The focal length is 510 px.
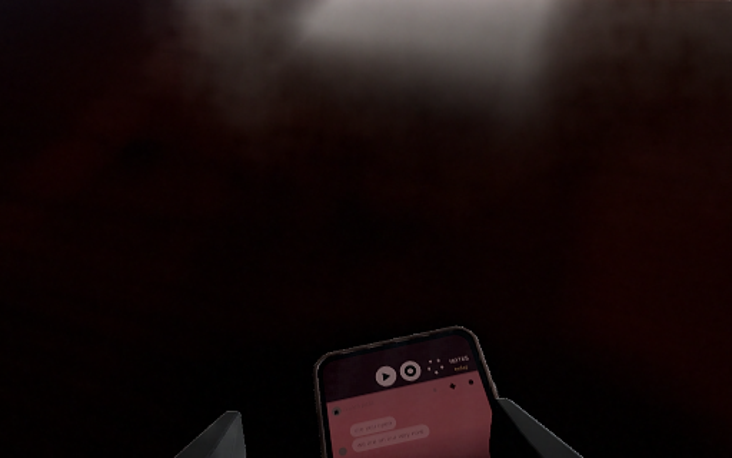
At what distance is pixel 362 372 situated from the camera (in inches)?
8.87

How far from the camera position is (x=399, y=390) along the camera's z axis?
21.8cm

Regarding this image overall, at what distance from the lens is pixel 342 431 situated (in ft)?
0.687

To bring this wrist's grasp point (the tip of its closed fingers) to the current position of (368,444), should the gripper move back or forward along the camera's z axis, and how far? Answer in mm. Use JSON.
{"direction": "forward", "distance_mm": 98}

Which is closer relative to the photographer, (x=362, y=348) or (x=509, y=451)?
(x=509, y=451)

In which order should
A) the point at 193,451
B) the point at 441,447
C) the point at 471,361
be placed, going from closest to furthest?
the point at 193,451 < the point at 441,447 < the point at 471,361

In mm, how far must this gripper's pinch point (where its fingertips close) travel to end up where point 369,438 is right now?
108

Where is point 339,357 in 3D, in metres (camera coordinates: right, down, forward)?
(-0.012, 0.058, 0.232)

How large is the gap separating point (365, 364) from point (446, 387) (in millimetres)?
37

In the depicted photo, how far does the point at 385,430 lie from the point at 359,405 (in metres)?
0.015

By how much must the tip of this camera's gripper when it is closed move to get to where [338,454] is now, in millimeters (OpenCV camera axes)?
(-11, 48, 96)

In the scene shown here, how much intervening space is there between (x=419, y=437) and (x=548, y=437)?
0.130 metres

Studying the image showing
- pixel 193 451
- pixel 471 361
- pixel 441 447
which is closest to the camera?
pixel 193 451

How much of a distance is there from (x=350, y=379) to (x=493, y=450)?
0.412 feet

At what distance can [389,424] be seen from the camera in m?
0.209

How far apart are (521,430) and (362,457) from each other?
131 millimetres

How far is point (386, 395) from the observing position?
21.7cm

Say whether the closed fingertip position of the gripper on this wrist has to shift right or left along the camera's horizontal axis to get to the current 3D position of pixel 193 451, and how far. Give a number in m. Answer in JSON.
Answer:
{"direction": "left", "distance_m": 0.029}

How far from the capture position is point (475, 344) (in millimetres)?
228

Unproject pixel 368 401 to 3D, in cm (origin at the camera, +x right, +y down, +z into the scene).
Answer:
(0.1, 7.4, 21.7)

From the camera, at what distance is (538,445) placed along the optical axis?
3.19 inches

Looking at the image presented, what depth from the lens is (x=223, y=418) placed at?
10.1 cm

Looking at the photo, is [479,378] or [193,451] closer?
[193,451]

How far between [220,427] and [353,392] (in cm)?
13.0

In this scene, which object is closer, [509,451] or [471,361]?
[509,451]

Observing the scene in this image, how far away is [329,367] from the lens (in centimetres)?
22.9

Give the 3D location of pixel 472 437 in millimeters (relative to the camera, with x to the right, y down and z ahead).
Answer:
(42, 83, 202)
